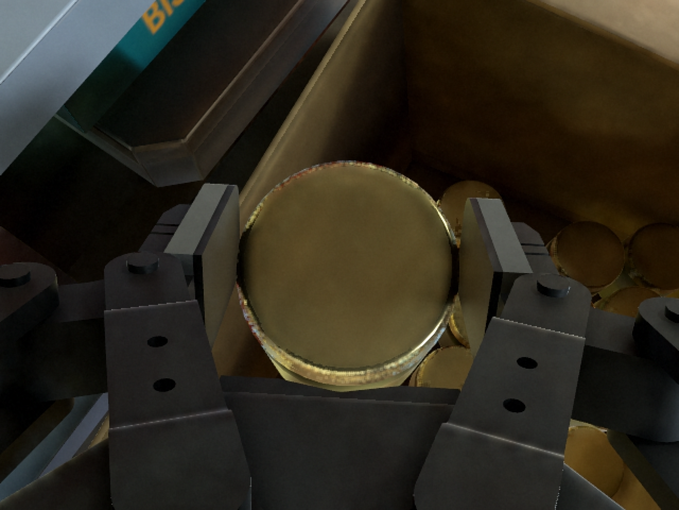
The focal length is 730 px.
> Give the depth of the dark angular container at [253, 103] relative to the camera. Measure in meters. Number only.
0.429
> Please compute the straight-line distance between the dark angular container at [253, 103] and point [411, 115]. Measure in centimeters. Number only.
15.0
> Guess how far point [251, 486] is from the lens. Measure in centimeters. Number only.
7.5
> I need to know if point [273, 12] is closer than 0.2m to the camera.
Nope
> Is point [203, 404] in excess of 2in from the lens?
Yep
